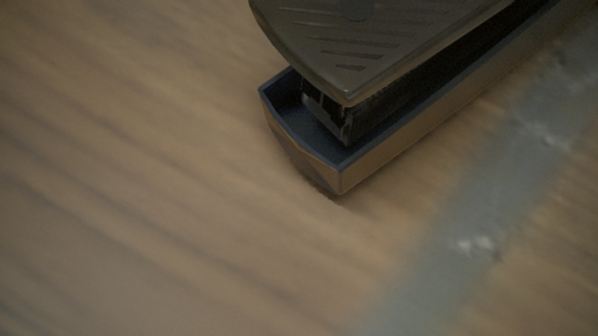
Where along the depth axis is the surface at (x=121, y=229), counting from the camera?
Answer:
47.9 centimetres
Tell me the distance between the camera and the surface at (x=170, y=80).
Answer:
49.7 centimetres
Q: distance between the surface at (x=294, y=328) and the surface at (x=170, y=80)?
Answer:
7.8 centimetres
